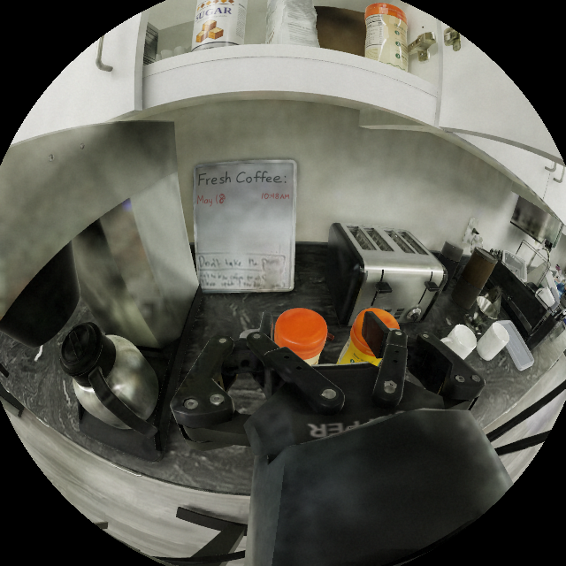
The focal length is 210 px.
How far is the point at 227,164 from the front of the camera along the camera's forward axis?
46.7cm

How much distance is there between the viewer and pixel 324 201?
0.552 meters

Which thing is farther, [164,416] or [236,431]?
[164,416]

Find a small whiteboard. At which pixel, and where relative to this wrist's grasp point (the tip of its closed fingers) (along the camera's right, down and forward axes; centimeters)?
(237,260), offset (-15.0, -8.9, 38.1)

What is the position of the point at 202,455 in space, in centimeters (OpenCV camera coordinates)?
(-13.8, 29.4, 25.5)

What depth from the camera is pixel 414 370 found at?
11.0 cm

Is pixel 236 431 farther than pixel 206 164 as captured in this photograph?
No

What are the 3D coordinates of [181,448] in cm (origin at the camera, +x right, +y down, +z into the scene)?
(-17.7, 29.0, 25.8)

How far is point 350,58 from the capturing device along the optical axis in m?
0.135

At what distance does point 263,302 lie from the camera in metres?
0.563

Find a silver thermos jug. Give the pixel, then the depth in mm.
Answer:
(113, 364), 237 mm

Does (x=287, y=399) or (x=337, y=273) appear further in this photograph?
(x=337, y=273)

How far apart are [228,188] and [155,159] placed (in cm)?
24.4

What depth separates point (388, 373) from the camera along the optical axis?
7.5 centimetres

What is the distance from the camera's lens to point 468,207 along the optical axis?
1.774ft

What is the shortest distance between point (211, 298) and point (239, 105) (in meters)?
0.517

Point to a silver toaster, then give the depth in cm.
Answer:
(370, 256), 41.3 cm

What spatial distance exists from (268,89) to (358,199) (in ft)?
1.475

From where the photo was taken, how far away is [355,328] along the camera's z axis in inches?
11.36

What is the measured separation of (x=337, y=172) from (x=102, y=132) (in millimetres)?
525
